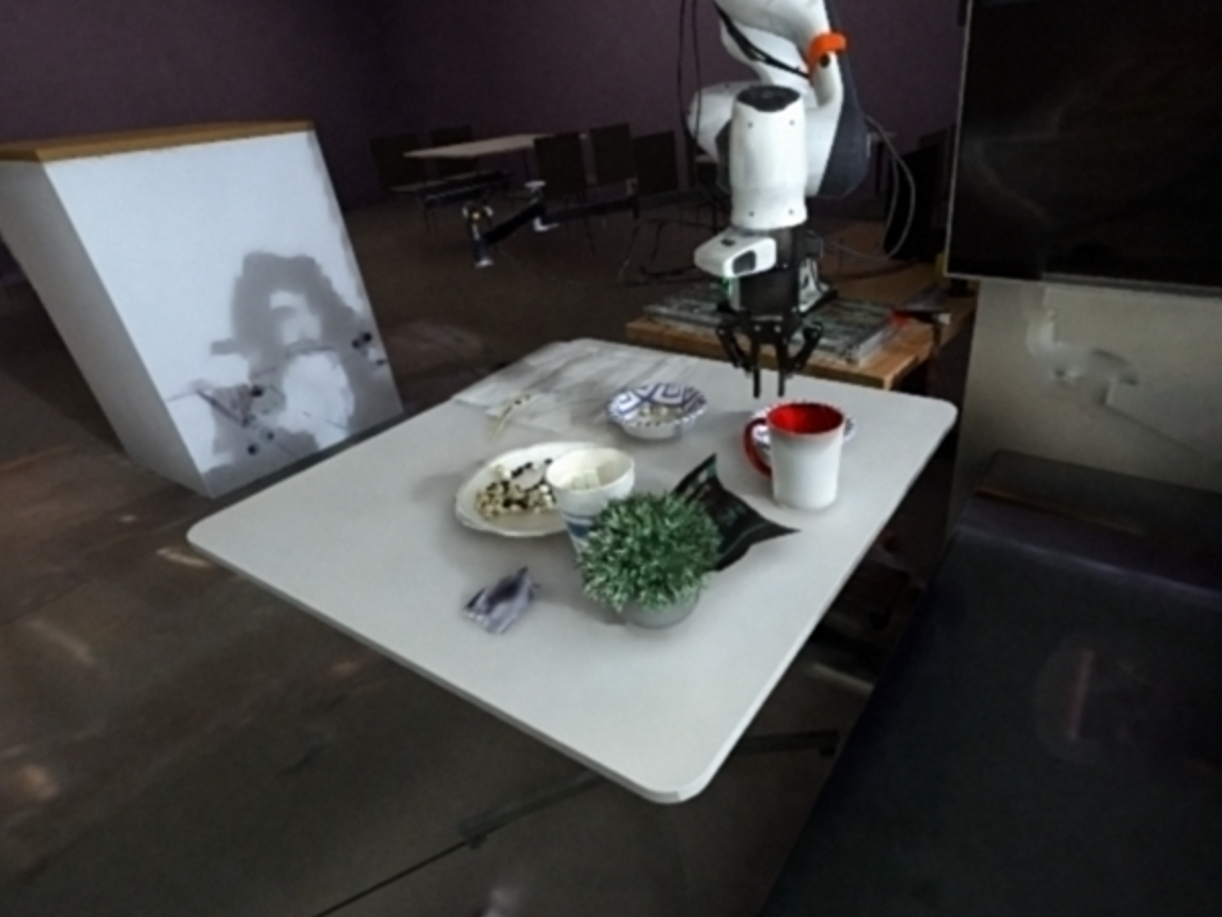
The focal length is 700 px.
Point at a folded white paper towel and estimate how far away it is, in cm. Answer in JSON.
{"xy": [587, 375], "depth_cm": 122.4}
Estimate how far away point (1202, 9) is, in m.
0.973
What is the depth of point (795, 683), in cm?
156.3
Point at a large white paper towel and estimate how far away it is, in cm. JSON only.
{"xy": [485, 392], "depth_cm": 118.5}
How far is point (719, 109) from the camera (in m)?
1.181
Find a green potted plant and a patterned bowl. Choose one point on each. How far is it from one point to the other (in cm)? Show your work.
Green potted plant: pixel (662, 581), depth ≈ 62.2 cm
Patterned bowl: pixel (689, 400), depth ≈ 107.0 cm
Offset in the image plane ≈ 21.5 cm
Depth offset = 107.0 - 62.2 = 44.8 cm
Distance = sqrt(offset in the image plane^2 + depth offset^2) = sqrt(21.5^2 + 44.8^2) = 49.7 cm
